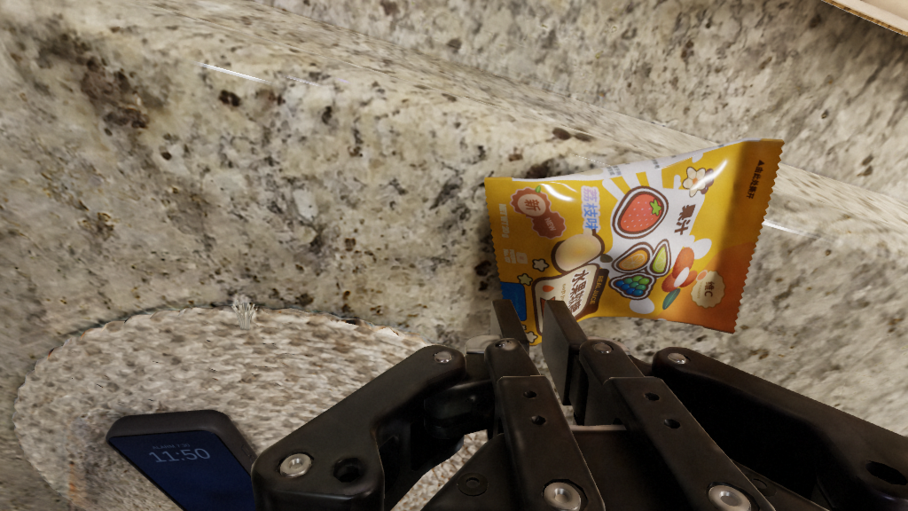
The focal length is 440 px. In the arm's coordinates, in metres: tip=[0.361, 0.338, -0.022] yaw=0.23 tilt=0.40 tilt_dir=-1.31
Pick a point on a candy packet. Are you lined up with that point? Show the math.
Candy packet: pixel (573, 224)
Where the gripper would land: (513, 262)
Gap right in the image ≈ 0.020 m
Gap up in the image ≈ 0.027 m
Image right, in the arm's axes = (cos(yaw), sin(yaw)) = (cos(0.23), sin(0.23)) = (0.974, 0.228)
Image up, in the arm's axes = (-sin(yaw), cos(yaw)) = (-0.228, 0.974)
Move = gap right · image right + gap up · image up = 0.020 · (0.974, 0.228) + 0.027 · (-0.228, 0.974) = (0.013, 0.031) m
New position = tip + move = (0.361, 0.338) + (0.013, 0.031) = (0.374, 0.369) m
Distance to move = √(0.013² + 0.031²) = 0.034 m
Lined up (within 0.02 m)? 0.034 ≥ 0.02, so no
